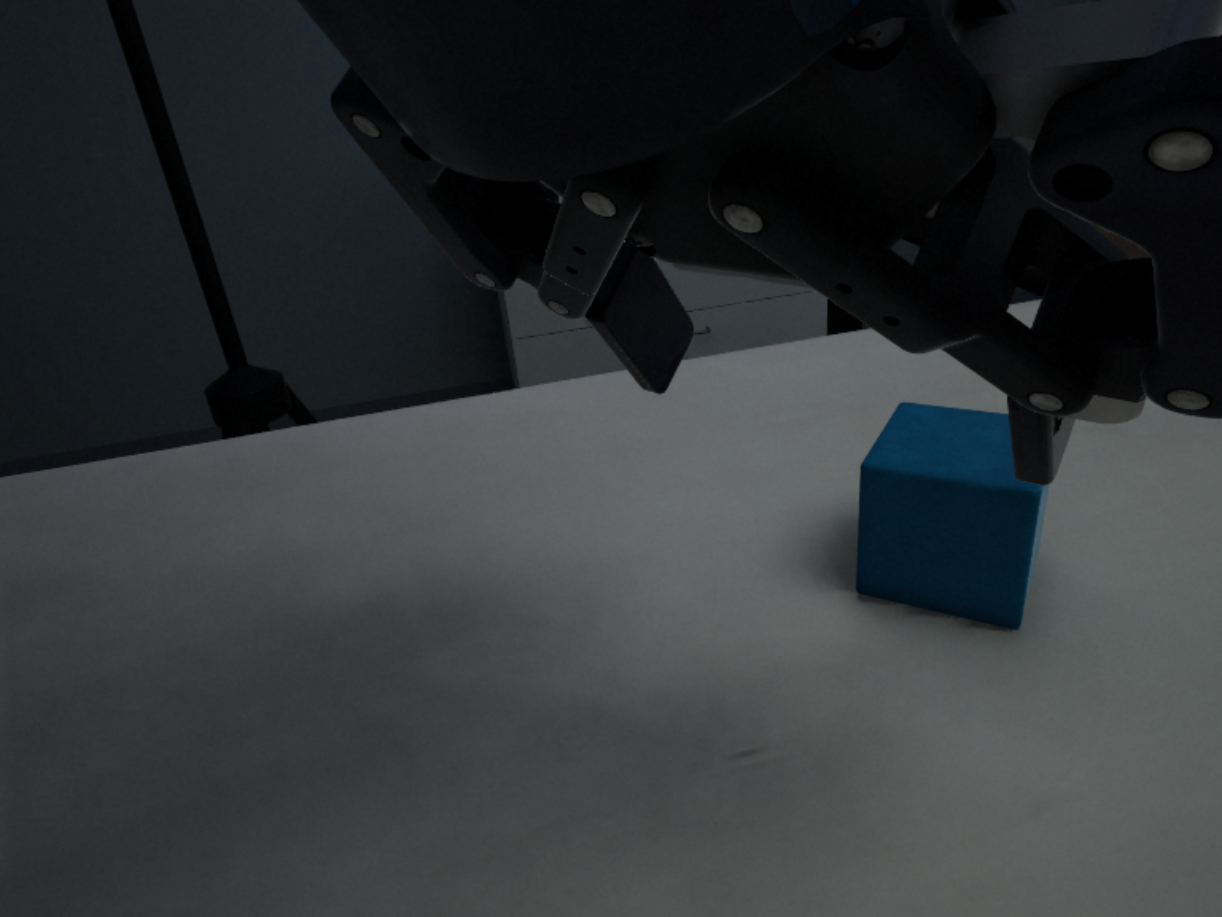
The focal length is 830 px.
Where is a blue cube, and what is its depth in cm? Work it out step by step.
Pixel: (926, 535)
Opposite edges: (933, 611), (965, 409)
Apparent size = √((965 − 933)² + (611 − 409)²) = 205 px
True size ≈ 6.7 cm
Distance = focal length × true size / apparent size = 830 × 6.7 / 205 = 27.1 cm
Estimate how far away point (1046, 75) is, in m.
0.09
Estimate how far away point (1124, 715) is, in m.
0.22
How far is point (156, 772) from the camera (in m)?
0.24
